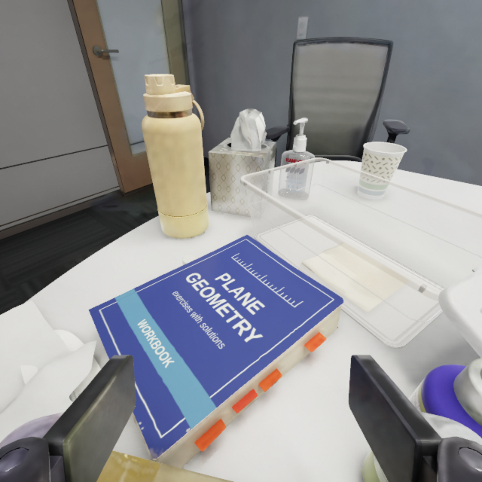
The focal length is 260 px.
Horizontal and vertical move so the jaws point at the yellow bottle at column 180, row 172? Don't use digits. -> Ninety-seven millimetres to the left; one hundred eighteen millimetres up
Tell me the horizontal and vertical moves to align the end effector with the point at column 116, row 478. Don't use digits. -> Seventy-nine millimetres to the left; one hundred five millimetres down
how far do the fingers have to go forward to get to the point at column 260, row 294
Don't use digits. -> Two hundred seven millimetres
Should the TCP slide left or right to align with the blue book at column 192, row 352? -> Left
What is the up/down distance the TCP must travel in the tool frame to align with the point at column 245, row 396? Don't use digits. -> One hundred seven millimetres down
By how much should the gripper move forward to bring its tips level with the blue book at column 192, row 352? Don't use digits. -> One hundred thirty-eight millimetres
Figure out whether the point at column 260, row 294 lies left or right of the hand. -> Right
I need to line up with the point at column 245, row 396. How far sideways? Don't use digits. -> Four millimetres to the right
